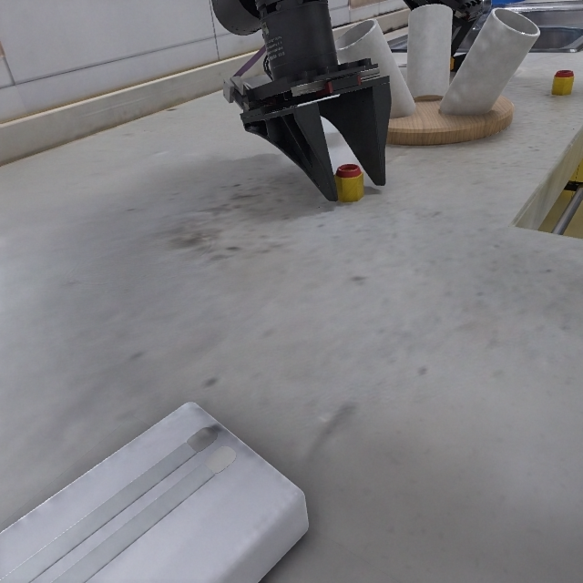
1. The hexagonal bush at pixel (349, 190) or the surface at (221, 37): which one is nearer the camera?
The hexagonal bush at pixel (349, 190).
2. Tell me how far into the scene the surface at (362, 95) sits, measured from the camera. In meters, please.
Roughly 0.412 meters.
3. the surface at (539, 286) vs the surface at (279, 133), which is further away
The surface at (279, 133).
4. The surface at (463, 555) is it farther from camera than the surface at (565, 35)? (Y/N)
N.
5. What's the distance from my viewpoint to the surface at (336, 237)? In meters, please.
Roughly 0.368 meters.
